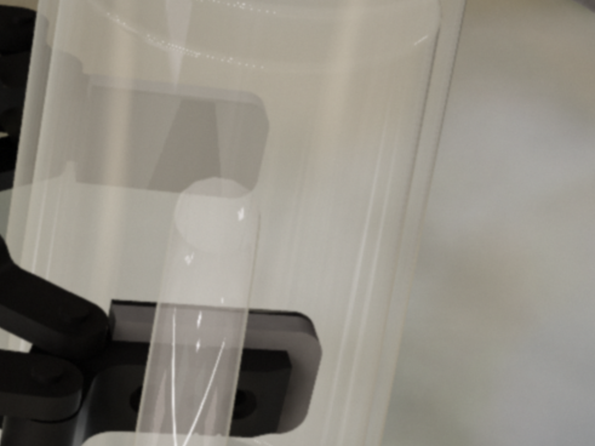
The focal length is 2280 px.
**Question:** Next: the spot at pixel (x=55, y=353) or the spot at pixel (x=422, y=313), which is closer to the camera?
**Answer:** The spot at pixel (x=55, y=353) sits closer.

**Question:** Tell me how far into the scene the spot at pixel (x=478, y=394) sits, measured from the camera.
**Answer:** Somewhere near 60.3 cm.

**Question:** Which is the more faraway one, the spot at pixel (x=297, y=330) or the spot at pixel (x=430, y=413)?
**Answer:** That would be the spot at pixel (x=430, y=413).

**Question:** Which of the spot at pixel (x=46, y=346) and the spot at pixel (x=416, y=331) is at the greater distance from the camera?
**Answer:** The spot at pixel (x=416, y=331), I'd say.

